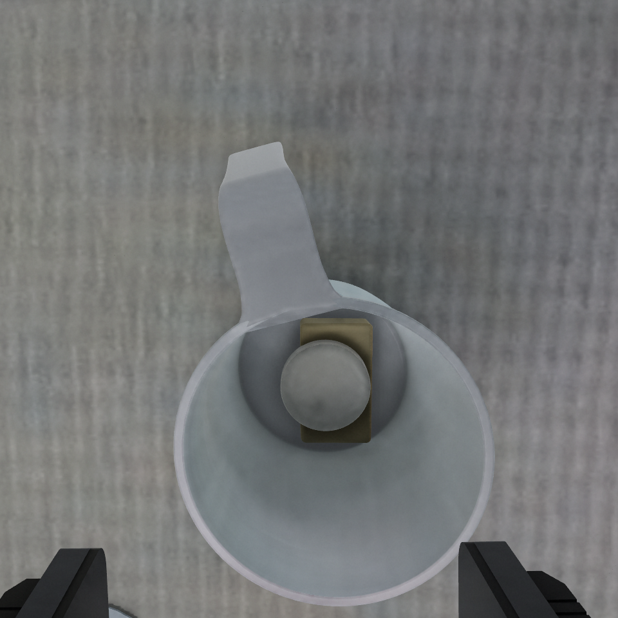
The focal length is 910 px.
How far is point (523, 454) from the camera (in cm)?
33.1
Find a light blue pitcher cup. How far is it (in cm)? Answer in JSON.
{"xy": [405, 485], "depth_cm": 27.6}
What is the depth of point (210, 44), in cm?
31.8
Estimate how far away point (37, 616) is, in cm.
12.4
